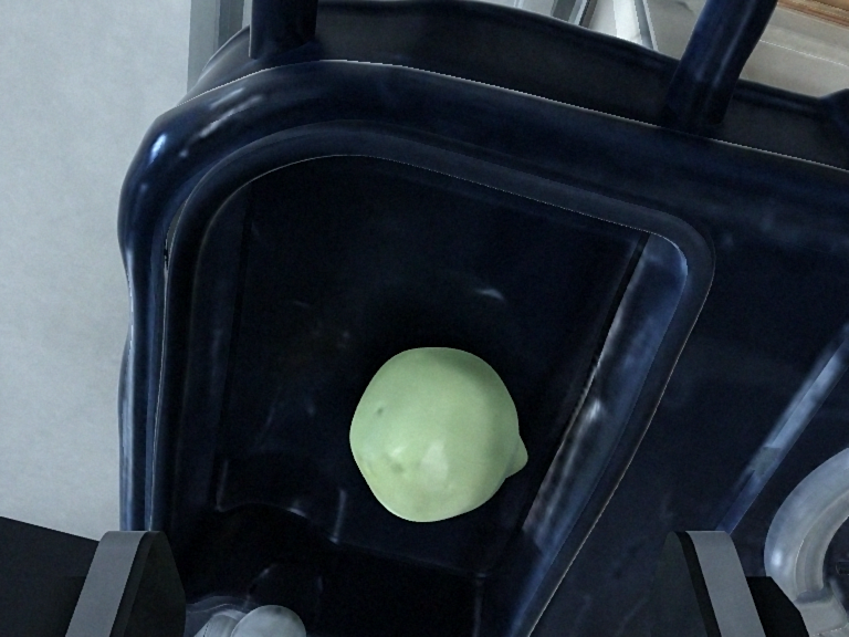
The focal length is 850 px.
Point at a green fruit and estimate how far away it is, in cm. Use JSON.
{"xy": [451, 453], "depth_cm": 16.4}
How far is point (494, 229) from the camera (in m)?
0.169
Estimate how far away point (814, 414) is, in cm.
15.5
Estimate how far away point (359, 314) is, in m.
0.186
